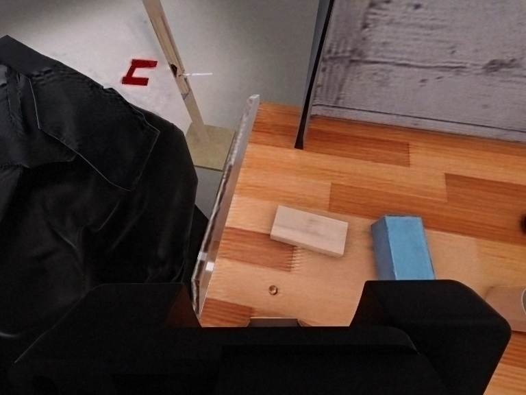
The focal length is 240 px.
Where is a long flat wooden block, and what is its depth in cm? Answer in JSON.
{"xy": [317, 231], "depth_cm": 19.4}
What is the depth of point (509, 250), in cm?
19.9
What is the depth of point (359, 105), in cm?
23.8
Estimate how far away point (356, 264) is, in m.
0.20
